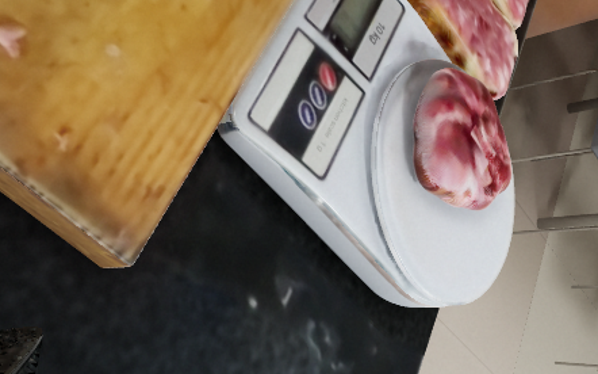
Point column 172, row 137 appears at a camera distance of 30.2 cm.
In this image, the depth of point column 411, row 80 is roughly 41.7 cm.
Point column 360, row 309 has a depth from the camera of 41.5 cm.
